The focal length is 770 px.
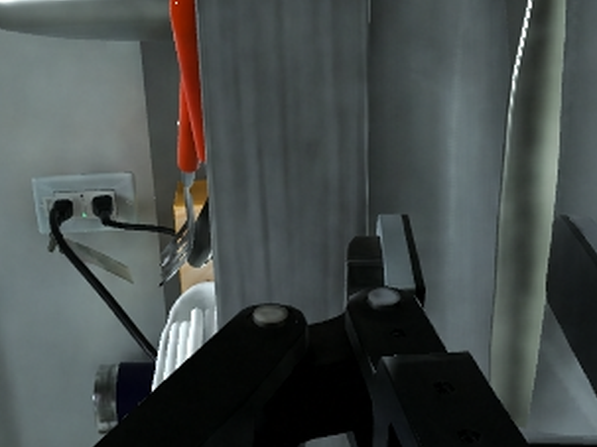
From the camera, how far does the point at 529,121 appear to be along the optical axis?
183 mm

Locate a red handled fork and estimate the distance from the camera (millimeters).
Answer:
(188,162), 329 millimeters

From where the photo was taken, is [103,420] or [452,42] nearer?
[452,42]

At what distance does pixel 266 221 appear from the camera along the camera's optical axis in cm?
18.5

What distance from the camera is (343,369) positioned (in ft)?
0.391

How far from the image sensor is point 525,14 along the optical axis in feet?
0.572

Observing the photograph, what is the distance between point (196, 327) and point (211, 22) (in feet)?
0.605

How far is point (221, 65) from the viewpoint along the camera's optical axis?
0.557 ft

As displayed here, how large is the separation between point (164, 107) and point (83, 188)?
13.7 centimetres

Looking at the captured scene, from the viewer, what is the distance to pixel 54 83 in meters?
0.834

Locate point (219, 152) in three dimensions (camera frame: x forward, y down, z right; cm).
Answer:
(17.8, -1.7, -1.8)

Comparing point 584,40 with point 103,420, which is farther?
point 103,420

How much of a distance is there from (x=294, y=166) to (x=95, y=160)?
730mm

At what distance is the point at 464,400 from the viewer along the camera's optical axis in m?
0.092

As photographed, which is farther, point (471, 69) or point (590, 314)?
point (471, 69)

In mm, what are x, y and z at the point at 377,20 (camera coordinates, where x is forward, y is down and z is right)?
(197, -53, 21)

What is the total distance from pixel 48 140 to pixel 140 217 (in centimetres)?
13.4

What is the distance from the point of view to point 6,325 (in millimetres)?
944
